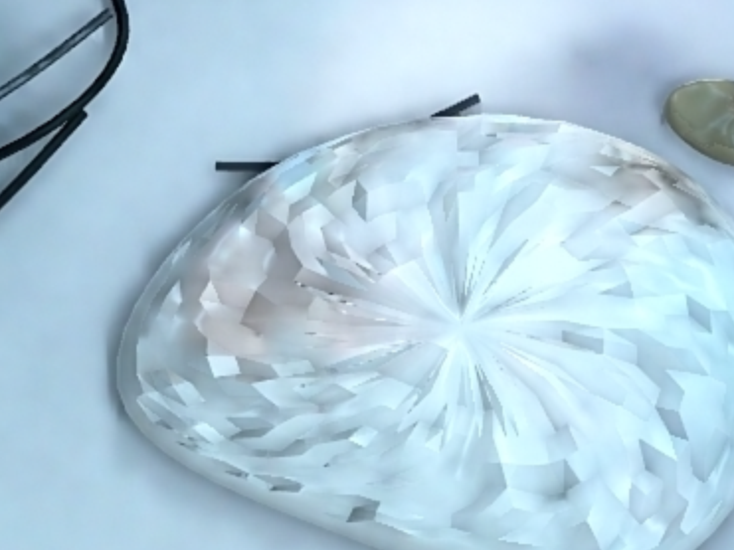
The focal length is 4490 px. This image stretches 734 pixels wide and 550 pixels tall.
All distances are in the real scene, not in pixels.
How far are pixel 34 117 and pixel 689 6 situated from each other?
314mm

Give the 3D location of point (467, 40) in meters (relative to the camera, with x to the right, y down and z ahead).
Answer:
(0.048, -0.111, 2.124)

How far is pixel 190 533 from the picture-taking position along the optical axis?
81.35 inches

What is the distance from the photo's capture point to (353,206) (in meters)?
2.07

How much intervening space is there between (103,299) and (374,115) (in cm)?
15.5

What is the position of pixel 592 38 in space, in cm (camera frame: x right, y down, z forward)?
(10.6, -11.2, 212.2)

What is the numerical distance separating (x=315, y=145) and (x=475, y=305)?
12.4 cm

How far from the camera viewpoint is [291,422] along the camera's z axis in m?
2.04

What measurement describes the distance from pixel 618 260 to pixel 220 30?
0.23m

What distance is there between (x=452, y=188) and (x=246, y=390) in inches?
5.23

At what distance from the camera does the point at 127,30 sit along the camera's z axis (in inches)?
83.48

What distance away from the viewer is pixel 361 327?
2051 millimetres

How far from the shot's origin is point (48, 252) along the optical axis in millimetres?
2104

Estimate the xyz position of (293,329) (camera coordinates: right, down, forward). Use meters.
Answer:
(-0.033, 0.025, 2.049)

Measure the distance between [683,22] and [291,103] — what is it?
0.620ft

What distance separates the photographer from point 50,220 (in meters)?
2.11

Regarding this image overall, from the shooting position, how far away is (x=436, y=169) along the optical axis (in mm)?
2073

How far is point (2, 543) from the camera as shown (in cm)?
206.8
